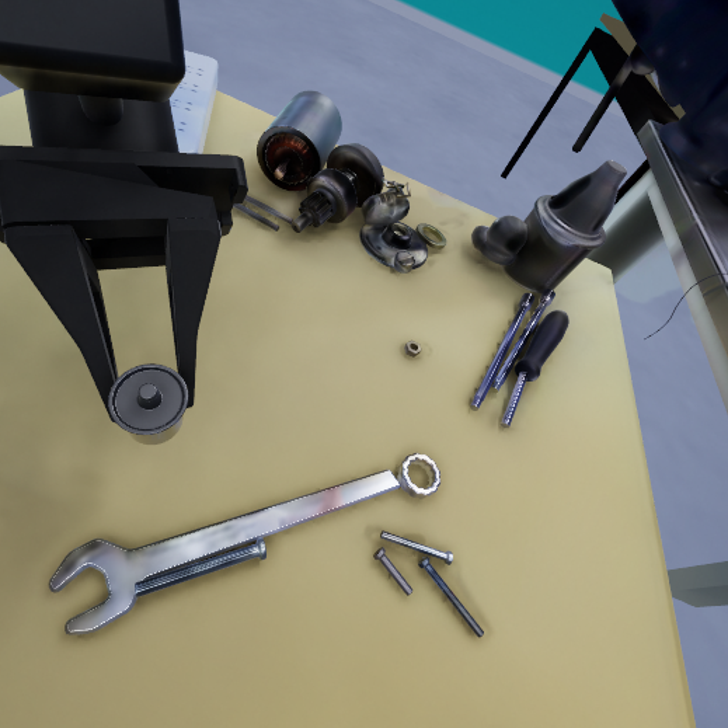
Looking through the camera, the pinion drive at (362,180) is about 384 millimeters away.
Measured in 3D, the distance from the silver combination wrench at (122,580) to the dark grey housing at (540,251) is 406 millimeters.
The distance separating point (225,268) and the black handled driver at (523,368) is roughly 259 millimeters.
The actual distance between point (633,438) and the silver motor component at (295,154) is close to 388 millimeters.
